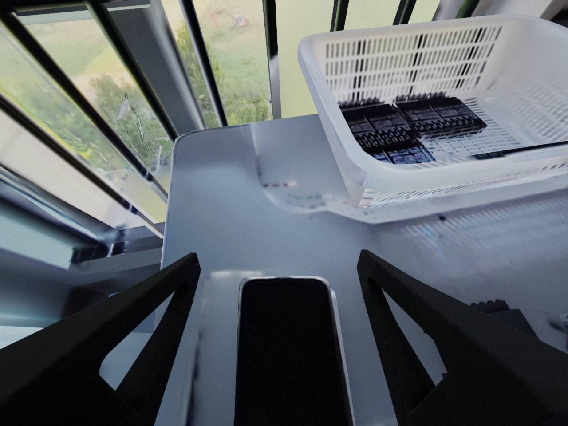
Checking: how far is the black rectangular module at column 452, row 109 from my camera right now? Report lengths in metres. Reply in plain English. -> It's 0.370 m away.
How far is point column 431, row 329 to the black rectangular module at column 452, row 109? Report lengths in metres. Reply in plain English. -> roughly 0.459 m
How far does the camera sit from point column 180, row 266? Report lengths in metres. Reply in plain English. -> About 0.094 m from the camera.
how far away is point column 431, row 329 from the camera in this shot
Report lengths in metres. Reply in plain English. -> That's 0.061 m.
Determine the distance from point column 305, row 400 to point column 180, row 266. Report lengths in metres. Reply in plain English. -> Estimated: 0.128 m.
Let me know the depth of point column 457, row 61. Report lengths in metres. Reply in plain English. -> Depth: 0.361 m.
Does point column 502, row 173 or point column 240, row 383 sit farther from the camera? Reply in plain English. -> Point column 502, row 173 is further away.
